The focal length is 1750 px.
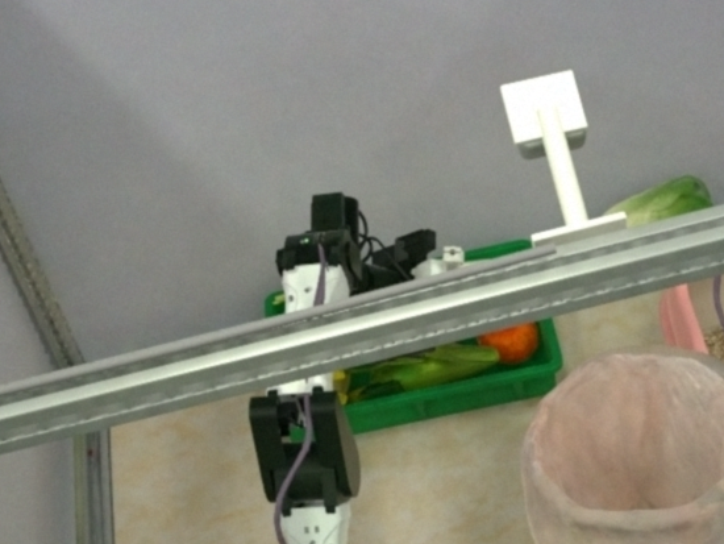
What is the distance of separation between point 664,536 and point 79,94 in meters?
0.93

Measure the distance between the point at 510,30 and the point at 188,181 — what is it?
0.46 metres

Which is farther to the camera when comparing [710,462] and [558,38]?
[558,38]

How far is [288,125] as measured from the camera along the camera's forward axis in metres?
2.25

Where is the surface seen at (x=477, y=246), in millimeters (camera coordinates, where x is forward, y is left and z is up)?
(2435, -161, 35)

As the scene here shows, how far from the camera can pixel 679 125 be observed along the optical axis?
233.8cm

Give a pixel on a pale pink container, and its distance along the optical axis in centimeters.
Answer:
(608,445), 190.4 centimeters

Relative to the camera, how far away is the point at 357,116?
2.25m

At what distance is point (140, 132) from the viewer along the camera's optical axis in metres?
2.22

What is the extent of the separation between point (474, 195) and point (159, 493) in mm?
581

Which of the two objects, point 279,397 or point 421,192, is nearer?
point 279,397

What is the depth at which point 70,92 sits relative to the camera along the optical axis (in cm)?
217.0

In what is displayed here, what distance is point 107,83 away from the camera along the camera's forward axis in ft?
7.11

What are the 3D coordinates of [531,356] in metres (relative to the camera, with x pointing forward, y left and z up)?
(2.275, -0.221, -0.110)

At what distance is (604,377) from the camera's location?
73.59 inches

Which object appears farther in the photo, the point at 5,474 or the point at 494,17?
the point at 494,17

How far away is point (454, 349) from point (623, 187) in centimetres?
36.9

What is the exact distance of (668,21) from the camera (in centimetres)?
222.1
